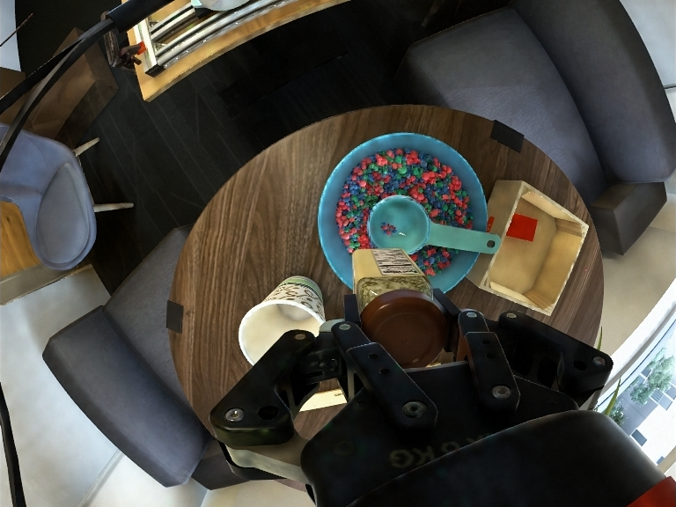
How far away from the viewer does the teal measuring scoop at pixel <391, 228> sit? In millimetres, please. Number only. 307
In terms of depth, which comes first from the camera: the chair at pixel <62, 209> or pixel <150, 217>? chair at pixel <62, 209>
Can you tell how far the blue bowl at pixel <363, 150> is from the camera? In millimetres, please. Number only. 269
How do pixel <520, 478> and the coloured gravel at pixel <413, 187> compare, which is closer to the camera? pixel <520, 478>
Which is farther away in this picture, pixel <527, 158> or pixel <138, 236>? pixel <138, 236>
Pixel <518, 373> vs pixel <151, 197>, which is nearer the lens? pixel <518, 373>
